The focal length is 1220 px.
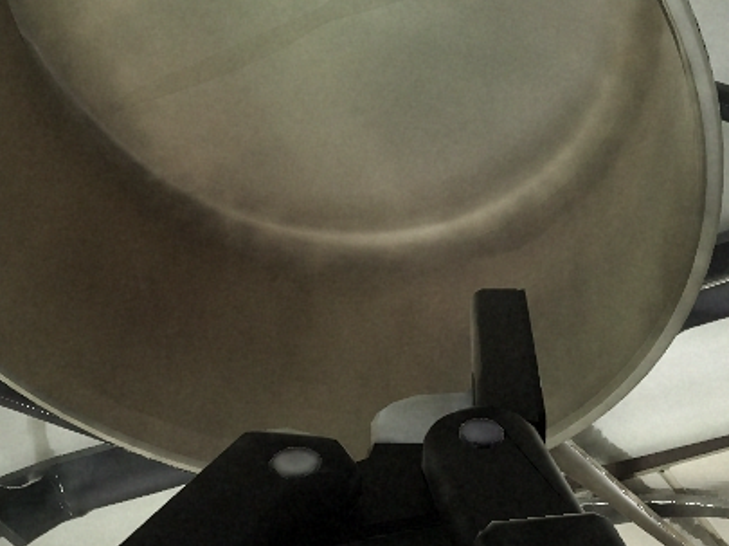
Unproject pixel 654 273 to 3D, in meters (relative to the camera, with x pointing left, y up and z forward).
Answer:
(-0.048, 0.000, 0.199)

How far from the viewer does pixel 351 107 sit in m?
0.258

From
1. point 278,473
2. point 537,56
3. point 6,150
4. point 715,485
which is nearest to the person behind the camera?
point 278,473

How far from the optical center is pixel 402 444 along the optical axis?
0.432ft

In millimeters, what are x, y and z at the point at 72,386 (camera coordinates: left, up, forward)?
(59, -23, 251)

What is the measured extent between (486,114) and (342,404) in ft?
0.218

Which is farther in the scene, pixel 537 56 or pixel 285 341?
pixel 285 341

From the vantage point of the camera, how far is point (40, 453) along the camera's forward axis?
44.1 cm

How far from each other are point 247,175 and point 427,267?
1.80 inches

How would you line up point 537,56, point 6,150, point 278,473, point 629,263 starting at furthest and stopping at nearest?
point 6,150 > point 537,56 > point 629,263 > point 278,473

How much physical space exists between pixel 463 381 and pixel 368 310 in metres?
0.037

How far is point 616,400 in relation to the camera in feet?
0.669

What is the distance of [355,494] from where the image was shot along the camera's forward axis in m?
0.119

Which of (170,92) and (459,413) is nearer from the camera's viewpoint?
(459,413)

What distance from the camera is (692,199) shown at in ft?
0.589

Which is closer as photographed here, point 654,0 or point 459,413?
point 459,413

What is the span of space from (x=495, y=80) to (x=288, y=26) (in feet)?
0.143

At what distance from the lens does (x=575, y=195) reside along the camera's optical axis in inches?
9.85

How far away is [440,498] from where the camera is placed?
116mm

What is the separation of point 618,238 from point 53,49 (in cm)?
12.9

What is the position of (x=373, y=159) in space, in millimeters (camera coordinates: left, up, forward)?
(-2, 25, 266)

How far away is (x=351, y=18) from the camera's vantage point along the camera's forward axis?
24.4 centimetres

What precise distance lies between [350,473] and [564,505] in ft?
0.068
